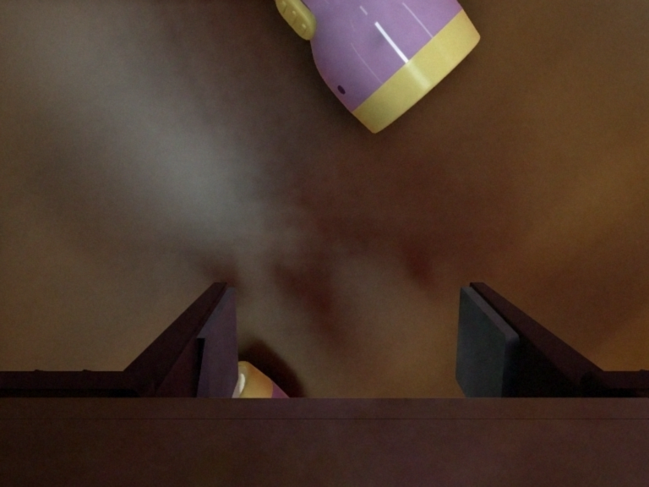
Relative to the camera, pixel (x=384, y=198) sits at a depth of 7.7 in.
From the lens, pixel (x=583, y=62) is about 7.6 in away.
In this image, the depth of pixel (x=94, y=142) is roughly 7.2 in.
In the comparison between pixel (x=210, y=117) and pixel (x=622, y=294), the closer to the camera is pixel (x=210, y=117).
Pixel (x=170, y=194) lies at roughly 7.4 in from the camera.
